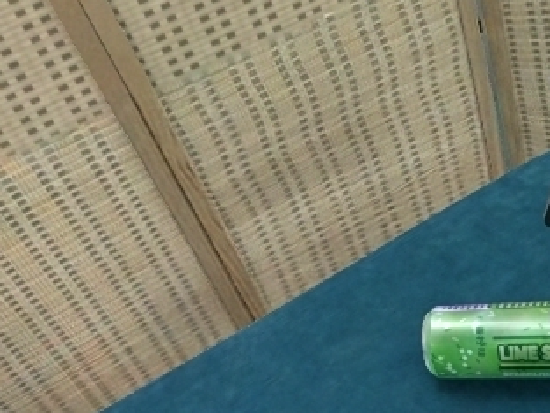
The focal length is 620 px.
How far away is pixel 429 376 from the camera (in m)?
0.490

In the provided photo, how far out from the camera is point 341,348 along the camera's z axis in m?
0.555

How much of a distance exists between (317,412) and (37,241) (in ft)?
1.700

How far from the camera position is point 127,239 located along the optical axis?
2.974 ft

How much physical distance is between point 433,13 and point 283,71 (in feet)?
0.772

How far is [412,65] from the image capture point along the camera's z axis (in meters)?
0.926

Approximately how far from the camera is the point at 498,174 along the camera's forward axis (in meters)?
1.042

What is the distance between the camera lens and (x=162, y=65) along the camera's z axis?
2.740ft

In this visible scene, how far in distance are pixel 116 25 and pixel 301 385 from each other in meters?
0.504

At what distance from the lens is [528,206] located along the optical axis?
62.4cm

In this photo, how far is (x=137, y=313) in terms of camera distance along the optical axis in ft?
3.132

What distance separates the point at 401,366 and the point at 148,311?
54.0 cm

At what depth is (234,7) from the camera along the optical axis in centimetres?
83.0

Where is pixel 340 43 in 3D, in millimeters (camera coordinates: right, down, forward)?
(94, -229, 886)

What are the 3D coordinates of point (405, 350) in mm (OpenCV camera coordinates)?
(113, 125, 524)

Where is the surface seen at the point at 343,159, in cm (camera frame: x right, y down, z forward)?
(10.9, -7.3, 96.8)

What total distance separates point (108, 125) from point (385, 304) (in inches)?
18.06
